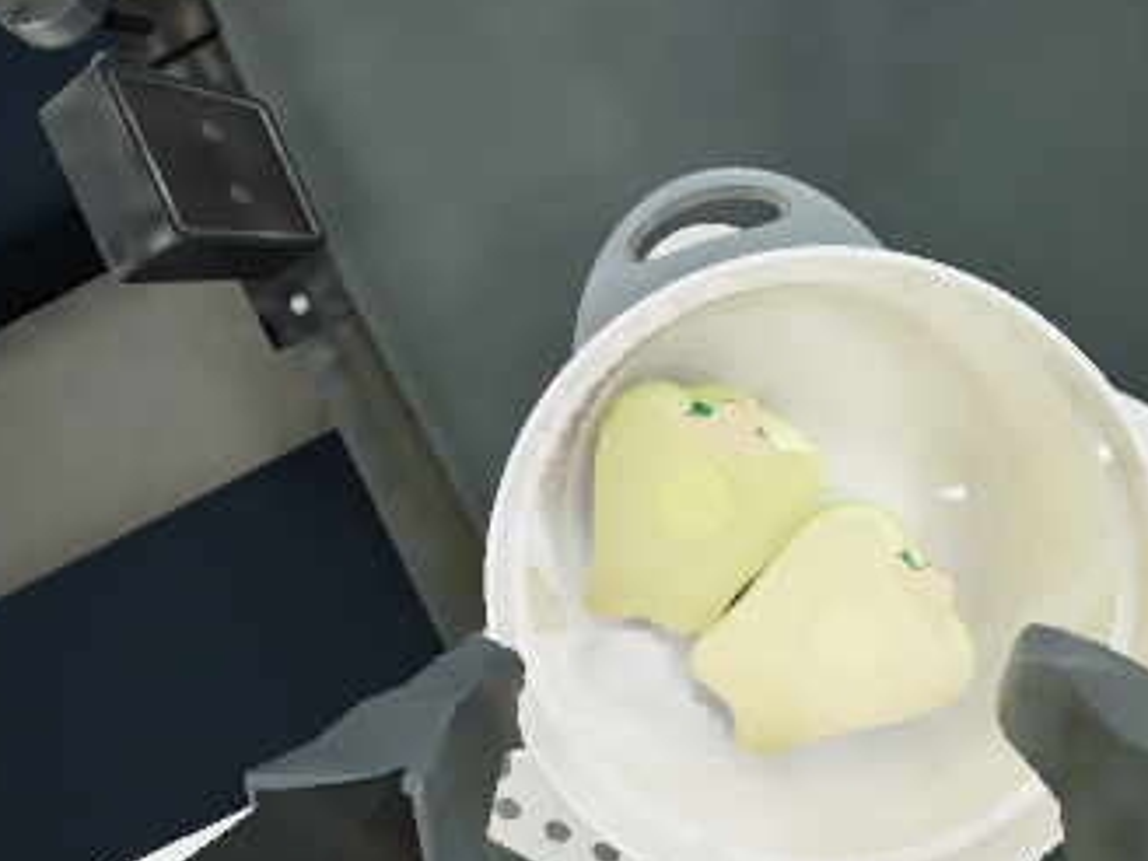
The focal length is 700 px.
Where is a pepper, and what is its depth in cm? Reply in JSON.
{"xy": [715, 463], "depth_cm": 14.7}
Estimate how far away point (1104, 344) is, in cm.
20.6
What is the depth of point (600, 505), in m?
0.150
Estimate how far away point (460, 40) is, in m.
0.210
